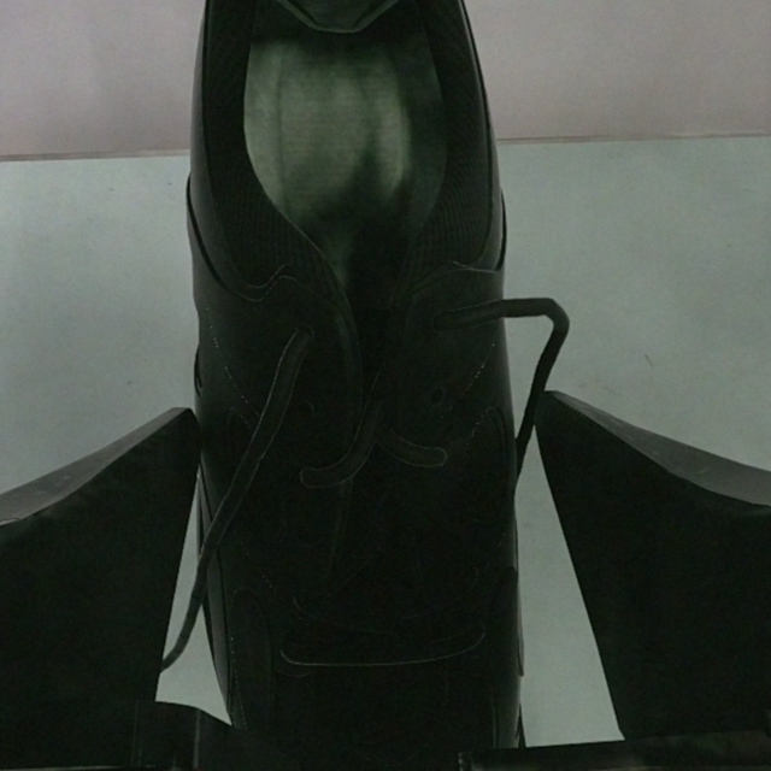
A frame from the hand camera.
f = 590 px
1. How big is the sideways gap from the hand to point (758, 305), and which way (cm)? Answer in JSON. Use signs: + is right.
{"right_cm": 27.5}
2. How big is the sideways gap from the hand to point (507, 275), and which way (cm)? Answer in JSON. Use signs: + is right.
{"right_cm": 10.2}
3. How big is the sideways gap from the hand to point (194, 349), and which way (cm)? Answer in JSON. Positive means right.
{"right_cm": -10.6}
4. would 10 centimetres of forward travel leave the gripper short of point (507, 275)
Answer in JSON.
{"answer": true}
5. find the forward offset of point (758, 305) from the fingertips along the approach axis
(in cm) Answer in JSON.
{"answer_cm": 18.8}
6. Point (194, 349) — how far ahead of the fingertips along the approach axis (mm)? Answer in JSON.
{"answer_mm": 152}
